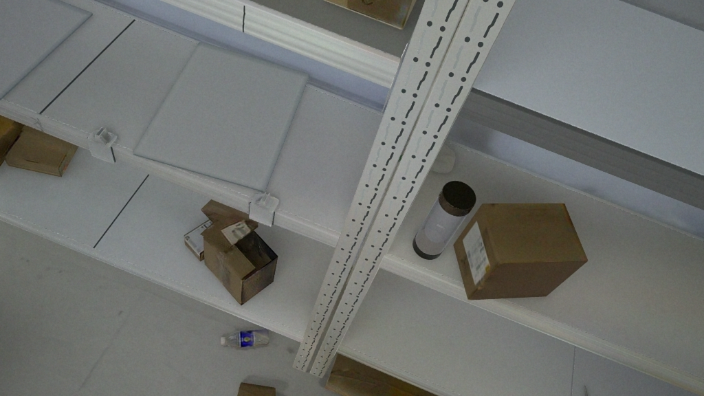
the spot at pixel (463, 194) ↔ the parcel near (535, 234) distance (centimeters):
16.3
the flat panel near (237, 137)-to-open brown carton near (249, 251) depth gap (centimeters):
48.9
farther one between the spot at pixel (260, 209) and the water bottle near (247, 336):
water bottle near (247, 336)
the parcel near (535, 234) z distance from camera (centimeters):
103.2
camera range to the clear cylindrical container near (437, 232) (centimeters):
106.2
